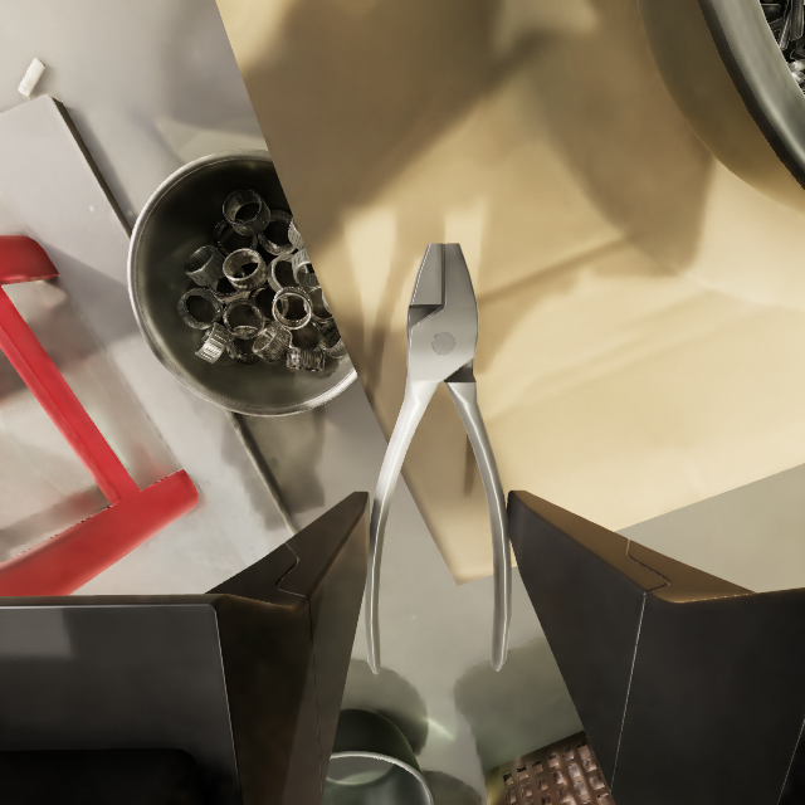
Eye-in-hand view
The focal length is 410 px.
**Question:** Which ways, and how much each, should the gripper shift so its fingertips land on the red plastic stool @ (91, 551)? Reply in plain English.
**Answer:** 24.9 centimeters left, 13.8 centimeters down and 18.6 centimeters forward in the hand's frame.

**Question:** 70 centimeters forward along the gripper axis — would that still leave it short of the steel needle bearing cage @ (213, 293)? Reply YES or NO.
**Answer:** NO

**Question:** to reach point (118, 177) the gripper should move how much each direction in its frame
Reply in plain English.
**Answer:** 26.1 centimeters left, 16.0 centimeters up and 31.5 centimeters forward from the fingertips.

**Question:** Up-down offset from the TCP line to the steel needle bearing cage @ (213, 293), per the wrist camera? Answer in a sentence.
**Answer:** Shift 5.8 centimeters up to line up.

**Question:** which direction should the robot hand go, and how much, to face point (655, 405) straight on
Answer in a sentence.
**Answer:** Shift 8.4 centimeters right and 1.7 centimeters up.

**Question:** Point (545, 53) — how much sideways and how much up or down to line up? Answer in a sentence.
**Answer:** The offset is 3.5 centimeters right and 12.3 centimeters up.

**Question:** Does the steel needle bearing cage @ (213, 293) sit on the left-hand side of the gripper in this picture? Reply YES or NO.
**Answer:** YES

